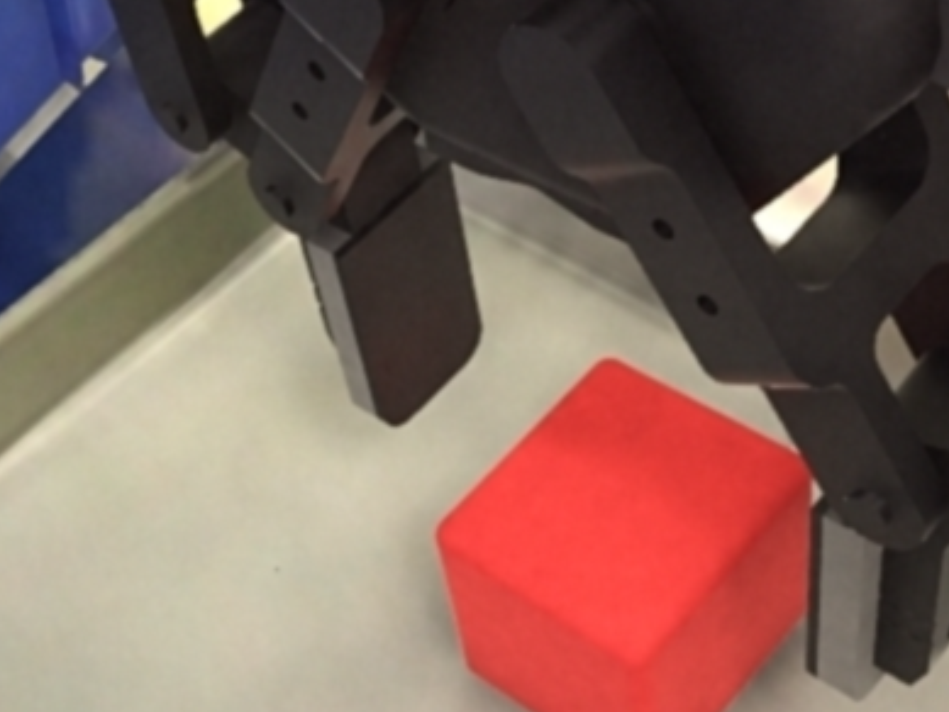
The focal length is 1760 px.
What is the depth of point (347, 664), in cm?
27.2
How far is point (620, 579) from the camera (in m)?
0.229
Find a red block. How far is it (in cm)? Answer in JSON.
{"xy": [647, 505], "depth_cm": 23.5}
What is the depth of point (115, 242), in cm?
32.1
